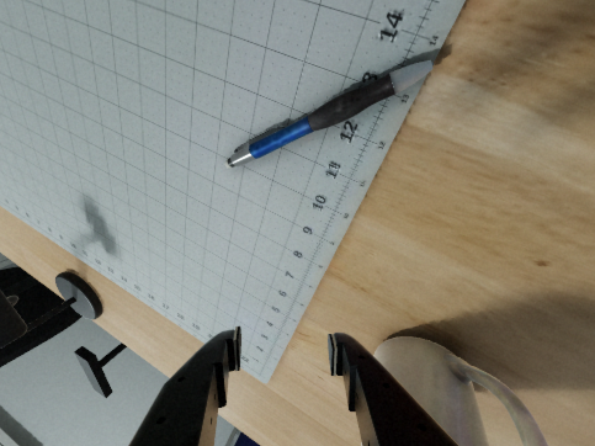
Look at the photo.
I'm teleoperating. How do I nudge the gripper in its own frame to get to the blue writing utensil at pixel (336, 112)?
right 21 millimetres, up 89 millimetres, forward 55 millimetres
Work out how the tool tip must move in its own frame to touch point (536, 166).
right 118 millimetres, up 60 millimetres, forward 41 millimetres
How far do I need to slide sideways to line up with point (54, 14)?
left 193 millimetres
